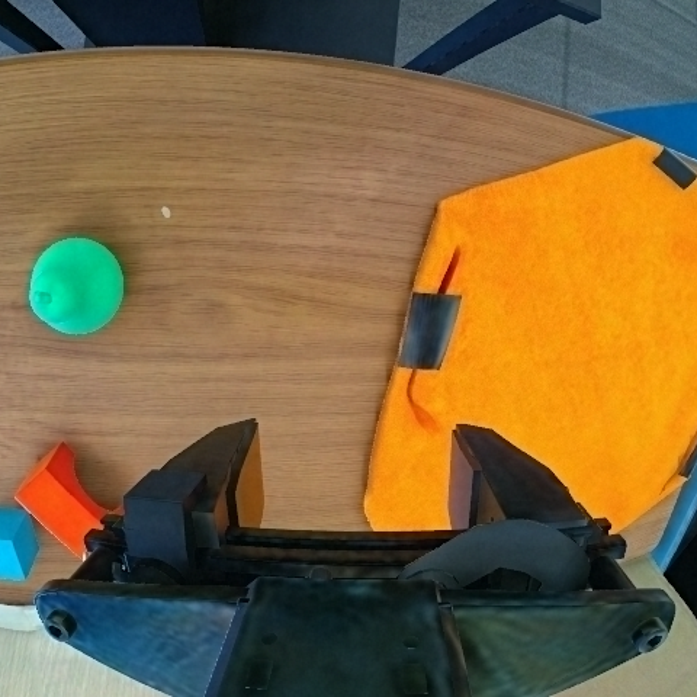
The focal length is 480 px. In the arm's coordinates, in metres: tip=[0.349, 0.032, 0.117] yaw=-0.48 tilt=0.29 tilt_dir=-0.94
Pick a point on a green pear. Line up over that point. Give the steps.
Green pear: at (95, 285)
Going straight down, the gripper lands at: (300, 338)
Offset right in the picture ≈ -0.086 m
Offset up in the picture ≈ 0.038 m
Picture right, in the arm's axes = (cos(yaw), sin(yaw)) = (cos(-0.48), sin(-0.48)) = (0.887, -0.462)
Picture up, in the arm's axes = (-sin(yaw), cos(yaw)) = (0.462, 0.887)
Move = offset right × picture right + offset up × picture up = -0.086 × (0.887, -0.462) + 0.038 × (0.462, 0.887) = (-0.059, 0.073) m
Goal = tip + move = (0.349, 0.032) + (-0.059, 0.073) = (0.290, 0.105) m
Length of the move = √((-0.059)² + 0.073²) = 0.094 m
Lined up already (within 0.02 m)? 0.094 ≥ 0.02, so no
